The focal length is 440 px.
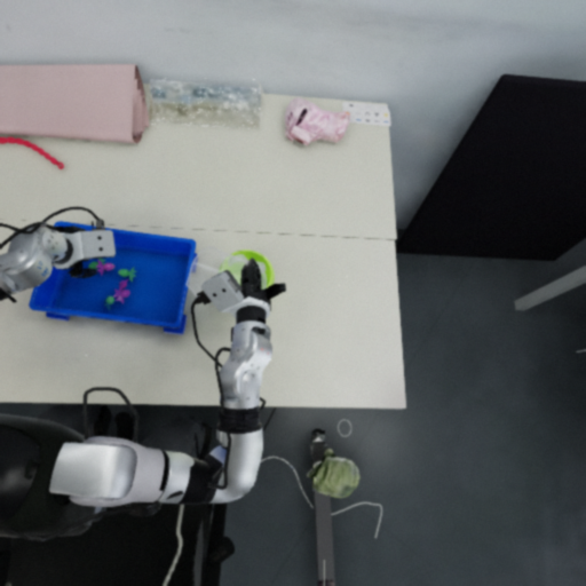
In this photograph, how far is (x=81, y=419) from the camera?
1.05 metres

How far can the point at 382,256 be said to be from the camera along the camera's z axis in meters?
1.06

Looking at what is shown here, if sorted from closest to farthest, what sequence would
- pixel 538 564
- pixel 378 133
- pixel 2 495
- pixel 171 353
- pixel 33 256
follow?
pixel 2 495, pixel 33 256, pixel 171 353, pixel 378 133, pixel 538 564

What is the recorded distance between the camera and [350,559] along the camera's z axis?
1.53 m

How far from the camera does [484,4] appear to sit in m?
0.94

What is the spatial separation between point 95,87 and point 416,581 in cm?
181.5

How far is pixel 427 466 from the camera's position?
1657mm

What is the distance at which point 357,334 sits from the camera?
998 millimetres

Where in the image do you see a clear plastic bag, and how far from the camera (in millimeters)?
[192, 105], 1117 millimeters

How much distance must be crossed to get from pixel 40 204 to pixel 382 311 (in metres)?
0.83

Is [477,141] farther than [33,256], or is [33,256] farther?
[477,141]

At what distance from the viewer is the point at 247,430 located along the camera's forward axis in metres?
0.64

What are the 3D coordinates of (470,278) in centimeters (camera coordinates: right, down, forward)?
(77.6, -6.2, 192.0)

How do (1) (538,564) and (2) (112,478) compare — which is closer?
(2) (112,478)

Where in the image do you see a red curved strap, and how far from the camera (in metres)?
(10, 141), 1.052 metres

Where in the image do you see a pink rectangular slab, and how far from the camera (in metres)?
[125, 119], 1.058 metres

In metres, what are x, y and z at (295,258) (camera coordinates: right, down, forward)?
(0.007, -0.083, 1.040)

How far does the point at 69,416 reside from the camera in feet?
3.26

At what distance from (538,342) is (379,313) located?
1197mm

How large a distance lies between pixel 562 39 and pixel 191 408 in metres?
1.55

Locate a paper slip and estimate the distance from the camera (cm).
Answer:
[359,113], 118.8 cm
